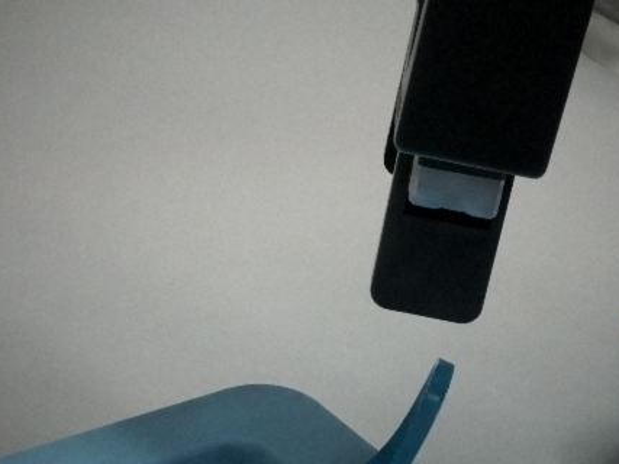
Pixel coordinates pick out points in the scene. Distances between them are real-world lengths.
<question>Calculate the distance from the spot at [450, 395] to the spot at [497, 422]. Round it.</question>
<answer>Approx. 0.02 metres</answer>
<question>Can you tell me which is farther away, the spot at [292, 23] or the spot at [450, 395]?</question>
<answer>The spot at [292, 23]</answer>
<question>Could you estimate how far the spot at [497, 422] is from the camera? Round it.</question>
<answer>Approx. 0.78 metres</answer>
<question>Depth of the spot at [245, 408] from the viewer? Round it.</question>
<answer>Approx. 0.60 metres</answer>
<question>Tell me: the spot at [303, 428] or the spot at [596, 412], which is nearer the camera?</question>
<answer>The spot at [303, 428]</answer>
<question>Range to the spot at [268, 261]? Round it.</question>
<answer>Approx. 0.87 metres</answer>
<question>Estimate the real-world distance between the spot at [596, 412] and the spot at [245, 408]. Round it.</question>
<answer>Approx. 0.21 metres</answer>
